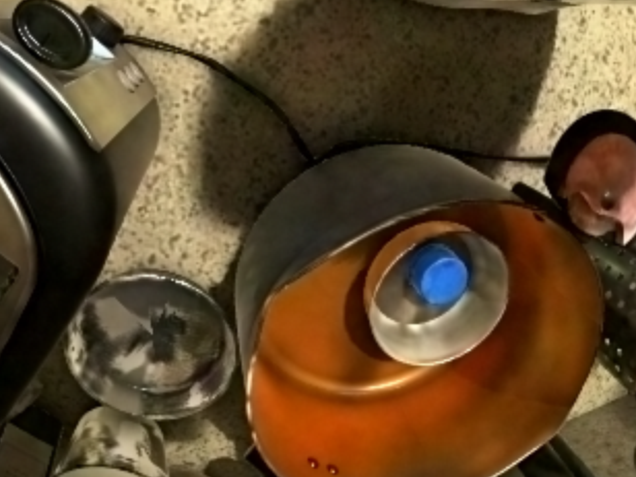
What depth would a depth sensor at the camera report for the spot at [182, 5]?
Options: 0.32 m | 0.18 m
0.32 m

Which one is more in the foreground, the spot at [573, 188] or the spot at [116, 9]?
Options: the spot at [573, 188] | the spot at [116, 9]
the spot at [573, 188]

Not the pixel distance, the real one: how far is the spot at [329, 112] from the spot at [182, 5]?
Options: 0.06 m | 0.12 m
0.12 m

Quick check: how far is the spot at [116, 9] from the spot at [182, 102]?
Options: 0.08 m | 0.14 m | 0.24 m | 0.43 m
0.08 m

